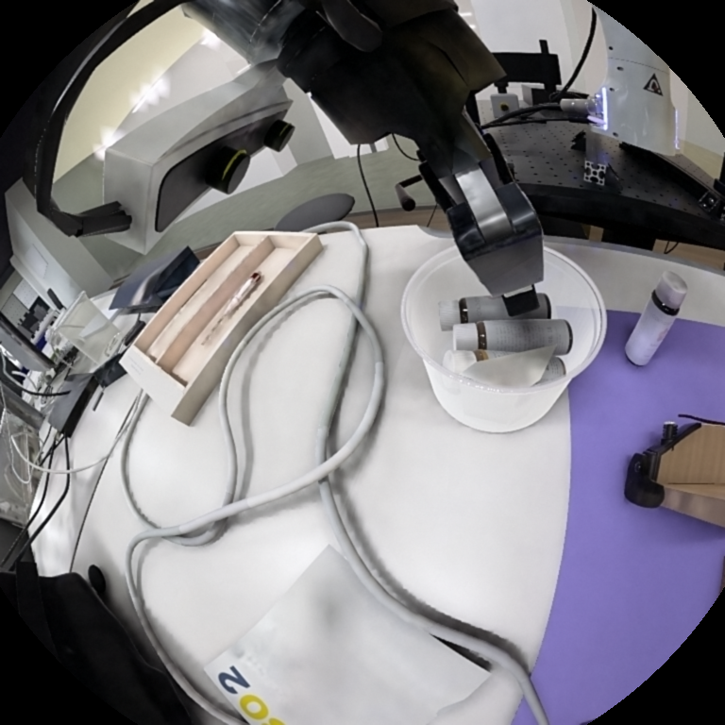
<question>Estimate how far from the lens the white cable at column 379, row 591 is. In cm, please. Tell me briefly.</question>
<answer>Depth: 12.3 centimeters.</answer>
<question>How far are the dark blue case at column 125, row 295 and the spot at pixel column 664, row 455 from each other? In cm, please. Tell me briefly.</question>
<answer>~86.6 centimeters</answer>
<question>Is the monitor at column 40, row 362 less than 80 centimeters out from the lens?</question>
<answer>yes</answer>
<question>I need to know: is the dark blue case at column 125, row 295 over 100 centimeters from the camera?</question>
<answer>no</answer>
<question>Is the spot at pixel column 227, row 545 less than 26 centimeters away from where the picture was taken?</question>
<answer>yes</answer>
